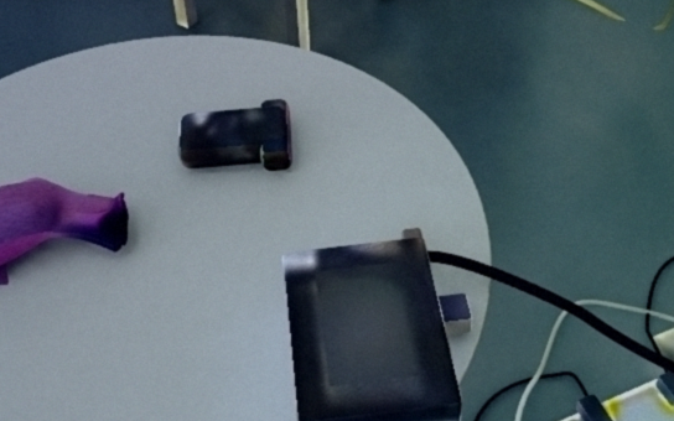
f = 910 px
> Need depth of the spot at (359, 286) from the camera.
57.3 centimeters
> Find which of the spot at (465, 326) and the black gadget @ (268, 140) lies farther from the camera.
The black gadget @ (268, 140)
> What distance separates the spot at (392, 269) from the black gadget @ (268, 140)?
17.9 centimeters
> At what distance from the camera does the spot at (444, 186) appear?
70.0 centimeters
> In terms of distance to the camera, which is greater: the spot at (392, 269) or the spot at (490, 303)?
The spot at (490, 303)
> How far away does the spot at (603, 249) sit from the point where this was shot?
152.7 centimeters
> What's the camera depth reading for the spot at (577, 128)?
172.8 centimeters
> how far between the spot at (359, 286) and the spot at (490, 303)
92.0 centimeters
